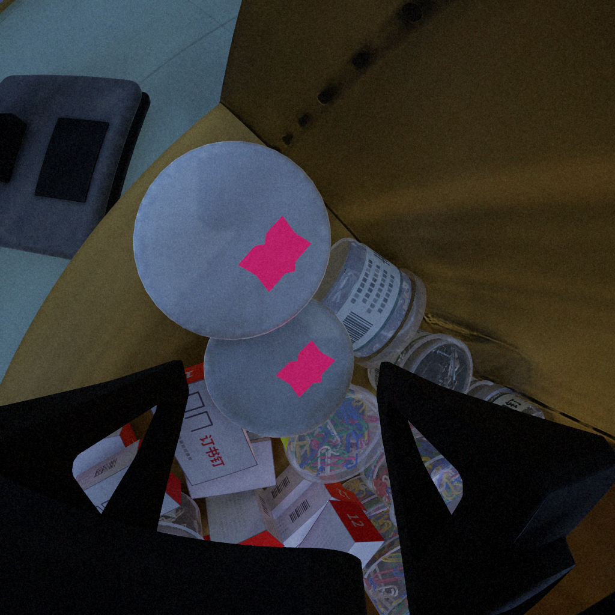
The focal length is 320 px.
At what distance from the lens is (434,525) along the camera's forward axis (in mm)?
66

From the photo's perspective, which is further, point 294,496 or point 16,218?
point 16,218

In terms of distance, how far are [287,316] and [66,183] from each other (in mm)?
764

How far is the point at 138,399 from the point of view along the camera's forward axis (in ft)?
0.23

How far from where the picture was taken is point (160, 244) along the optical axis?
78 millimetres

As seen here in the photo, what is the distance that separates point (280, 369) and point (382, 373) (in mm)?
37

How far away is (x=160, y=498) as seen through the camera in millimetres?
76

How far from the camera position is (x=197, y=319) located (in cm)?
8.5

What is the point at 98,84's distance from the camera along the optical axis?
52.1cm

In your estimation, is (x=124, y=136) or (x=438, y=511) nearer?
(x=438, y=511)

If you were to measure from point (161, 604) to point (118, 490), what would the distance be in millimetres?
73

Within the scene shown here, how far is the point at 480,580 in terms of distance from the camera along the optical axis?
3.2 cm

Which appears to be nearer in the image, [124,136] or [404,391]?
[404,391]

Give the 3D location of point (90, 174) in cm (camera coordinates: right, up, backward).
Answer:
(-49.3, 30.2, -56.2)

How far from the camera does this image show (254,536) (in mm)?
135

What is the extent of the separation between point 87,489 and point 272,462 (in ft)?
0.34

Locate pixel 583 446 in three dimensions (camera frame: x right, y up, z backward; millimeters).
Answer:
(39, -20, -30)
